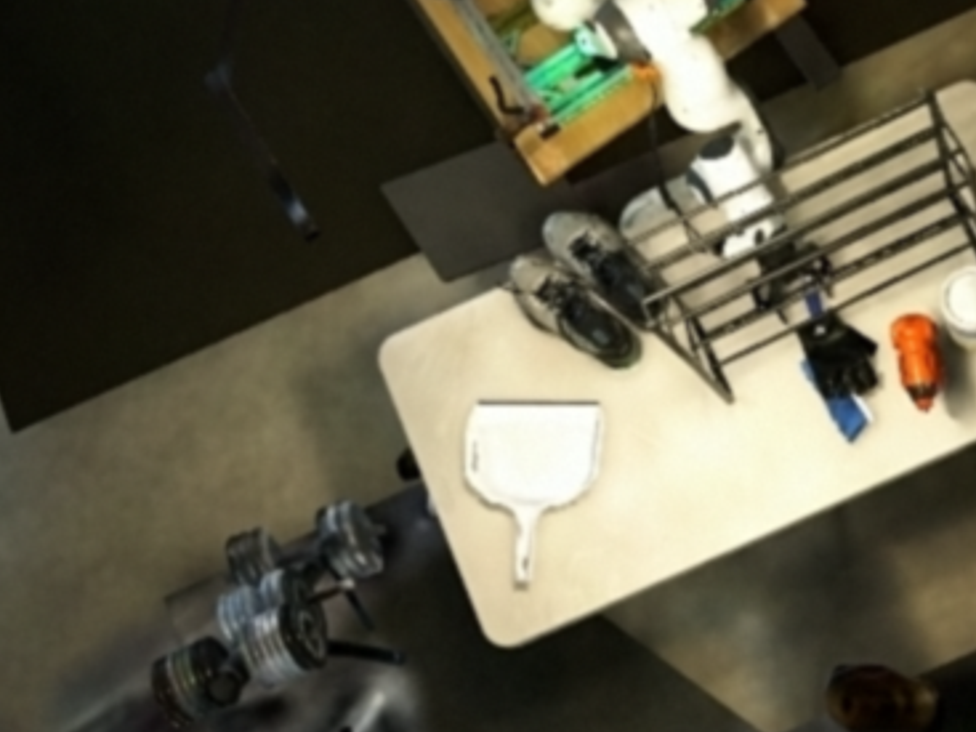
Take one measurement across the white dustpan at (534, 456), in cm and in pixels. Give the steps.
True span ≈ 28.1 cm
Edge pixels: (534, 402), (534, 552)
Span in the image = 552 - 402 = 150 px
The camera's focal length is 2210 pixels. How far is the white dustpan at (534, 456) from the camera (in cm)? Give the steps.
Depth = focal length · true span / span in the image = 2210 · 28.1 / 150 = 414.0 cm
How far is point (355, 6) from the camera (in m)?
5.097
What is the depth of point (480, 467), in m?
3.994
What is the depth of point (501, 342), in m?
4.035
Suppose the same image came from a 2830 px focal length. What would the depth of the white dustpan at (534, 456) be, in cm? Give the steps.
Depth = focal length · true span / span in the image = 2830 · 28.1 / 150 = 530.2 cm
